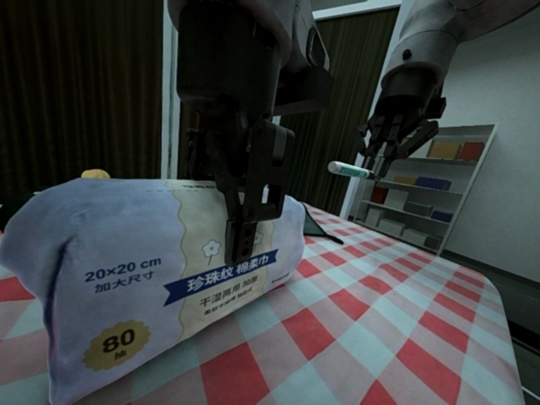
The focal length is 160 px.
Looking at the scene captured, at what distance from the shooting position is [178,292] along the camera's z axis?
0.106m

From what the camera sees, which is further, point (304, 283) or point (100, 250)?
point (304, 283)

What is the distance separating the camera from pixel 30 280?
0.076 metres

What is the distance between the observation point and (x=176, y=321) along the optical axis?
0.110 m

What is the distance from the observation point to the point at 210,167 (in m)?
0.139

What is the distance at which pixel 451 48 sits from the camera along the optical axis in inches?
9.56

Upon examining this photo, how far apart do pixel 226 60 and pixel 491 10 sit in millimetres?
362

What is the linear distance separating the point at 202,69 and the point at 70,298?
0.138 m

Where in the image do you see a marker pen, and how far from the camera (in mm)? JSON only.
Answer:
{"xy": [347, 169], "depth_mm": 232}

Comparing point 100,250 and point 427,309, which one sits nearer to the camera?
point 100,250

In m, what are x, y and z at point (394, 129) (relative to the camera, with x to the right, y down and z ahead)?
(0.210, -0.122, 0.275)

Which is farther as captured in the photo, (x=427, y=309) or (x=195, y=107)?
(x=427, y=309)

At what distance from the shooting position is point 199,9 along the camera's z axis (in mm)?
92

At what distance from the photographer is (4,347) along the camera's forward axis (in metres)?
0.119

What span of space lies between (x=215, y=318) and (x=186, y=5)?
214 millimetres

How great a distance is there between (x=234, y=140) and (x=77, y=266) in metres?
0.104

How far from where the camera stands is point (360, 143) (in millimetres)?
316

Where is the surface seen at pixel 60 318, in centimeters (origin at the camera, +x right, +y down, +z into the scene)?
(-10.0, 5.5, 7.8)
